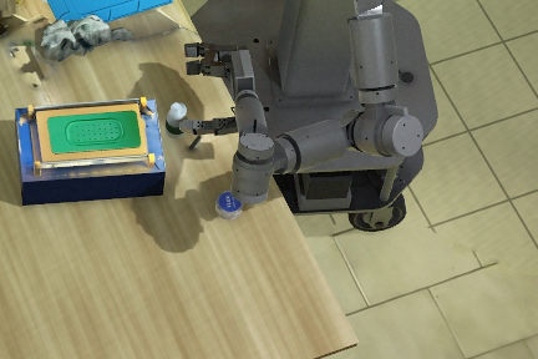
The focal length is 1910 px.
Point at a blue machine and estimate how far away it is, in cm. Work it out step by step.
Location: (92, 182)
Endpoints: (17, 156), (161, 145)
Span in pixels = √((161 − 17)² + (156 − 145)²) = 144 px
Physical span ≈ 26.6 cm
Distance from the camera = focal length × physical span / span in pixels = 1910 × 26.6 / 144 = 352.8 cm
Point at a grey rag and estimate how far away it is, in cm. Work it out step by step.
Location: (70, 36)
Endpoints: (81, 18), (90, 52)
Span in pixels = √((90 − 81)² + (52 − 18)²) = 35 px
Physical span ≈ 6.9 cm
Distance from the camera = focal length × physical span / span in pixels = 1910 × 6.9 / 35 = 376.5 cm
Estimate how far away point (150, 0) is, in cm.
381.7
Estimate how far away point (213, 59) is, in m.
3.463
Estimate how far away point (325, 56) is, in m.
4.090
